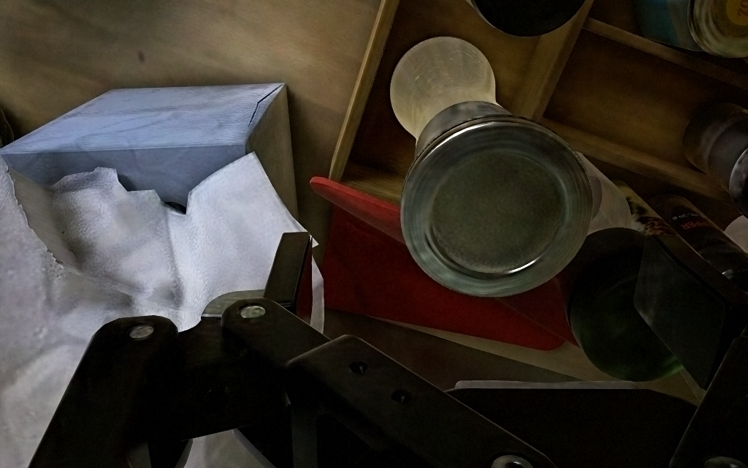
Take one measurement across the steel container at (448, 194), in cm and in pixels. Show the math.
Physical span ≈ 5.5 cm
Edge pixels: (404, 237), (529, 118)
Apparent span = √((529 - 404)² + (237 - 118)²) = 173 px
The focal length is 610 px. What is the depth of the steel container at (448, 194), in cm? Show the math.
Depth = focal length · physical span / apparent span = 610 · 5.5 / 173 = 19.4 cm
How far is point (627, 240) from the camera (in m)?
0.246
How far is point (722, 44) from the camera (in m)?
0.284
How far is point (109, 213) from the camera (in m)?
0.245
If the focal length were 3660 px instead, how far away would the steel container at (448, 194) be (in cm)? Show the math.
Depth = focal length · physical span / apparent span = 3660 · 5.5 / 173 = 116.4 cm
